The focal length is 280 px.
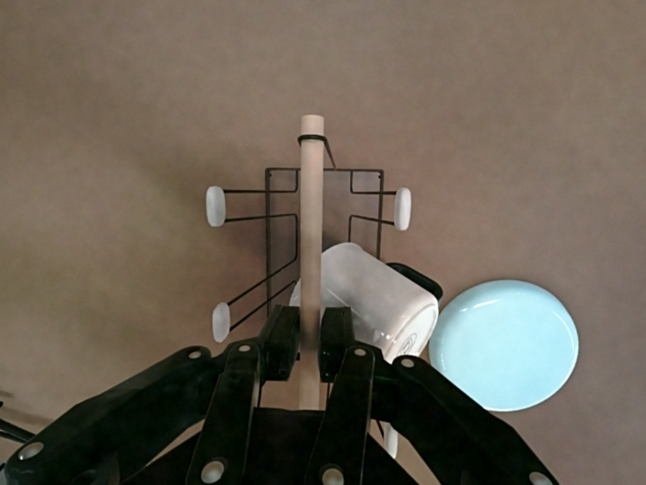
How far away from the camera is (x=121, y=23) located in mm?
329

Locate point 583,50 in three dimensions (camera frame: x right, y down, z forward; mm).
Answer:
(280, -207, 307)

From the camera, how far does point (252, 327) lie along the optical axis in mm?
395

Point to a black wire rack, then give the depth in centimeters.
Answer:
[299,232], 33.1 centimeters

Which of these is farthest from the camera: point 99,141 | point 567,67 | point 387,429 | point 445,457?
point 99,141

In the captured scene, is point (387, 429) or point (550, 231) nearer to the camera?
point (387, 429)

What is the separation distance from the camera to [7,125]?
0.36 m

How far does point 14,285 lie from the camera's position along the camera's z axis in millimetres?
404

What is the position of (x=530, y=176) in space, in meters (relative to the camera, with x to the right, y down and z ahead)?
(0.244, -0.077, 0.335)

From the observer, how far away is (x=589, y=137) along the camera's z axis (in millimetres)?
323

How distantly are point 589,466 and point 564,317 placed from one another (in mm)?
254

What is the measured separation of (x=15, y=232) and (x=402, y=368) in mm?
535

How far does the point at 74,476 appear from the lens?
0.07m

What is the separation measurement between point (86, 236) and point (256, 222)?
23.5 cm

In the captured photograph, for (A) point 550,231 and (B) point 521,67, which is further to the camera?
(A) point 550,231

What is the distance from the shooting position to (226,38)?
1.067 ft

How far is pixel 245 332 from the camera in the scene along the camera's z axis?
0.40 metres
